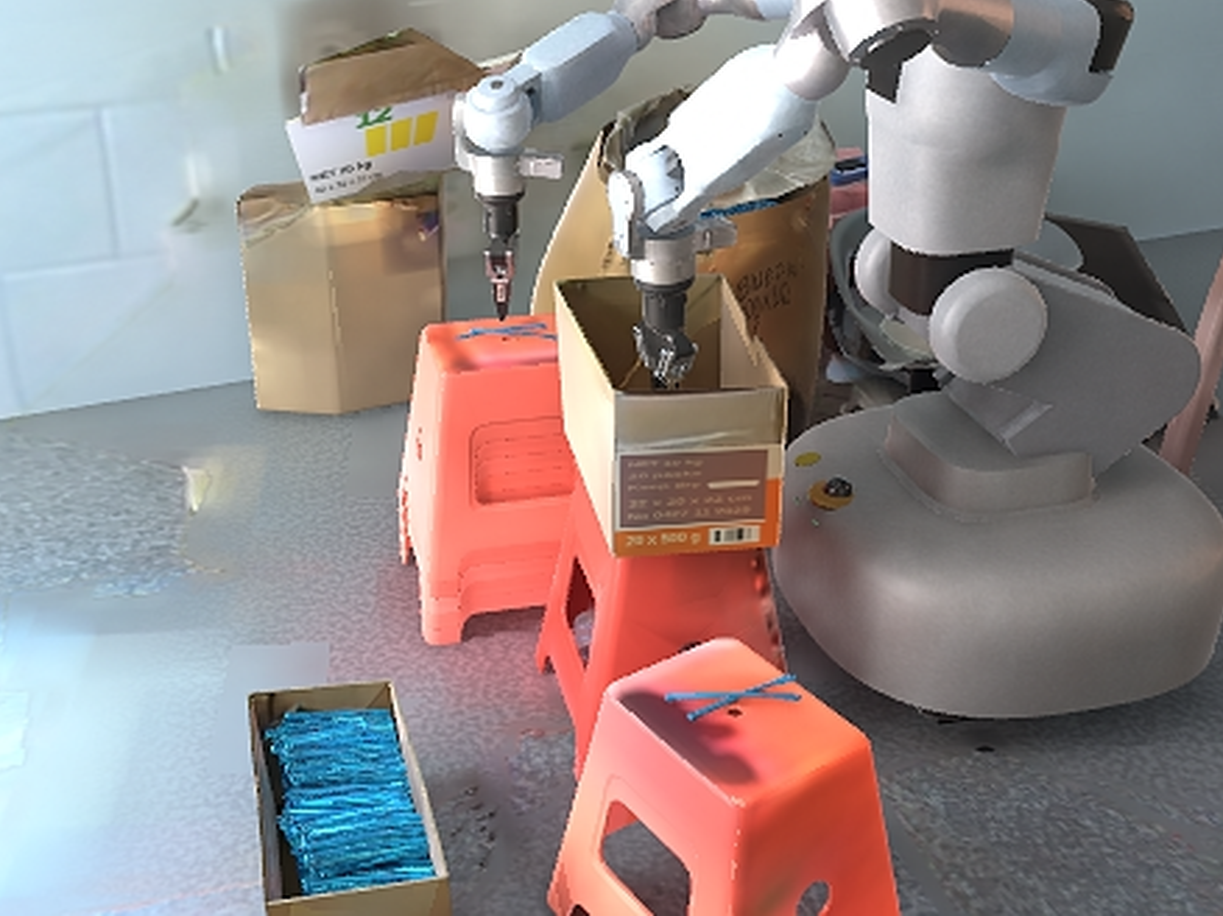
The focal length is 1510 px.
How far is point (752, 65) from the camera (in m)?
1.506
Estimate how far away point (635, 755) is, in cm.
158.6
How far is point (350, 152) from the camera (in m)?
2.710
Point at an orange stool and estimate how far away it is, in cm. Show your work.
Pixel: (788, 816)
Edge pixels: (581, 776), (876, 776)
Apparent span = 876 - 581 = 295 px
Actual span ≈ 31.8 cm
Depth = focal length × actual span / apparent span = 1510 × 31.8 / 295 = 162.8 cm
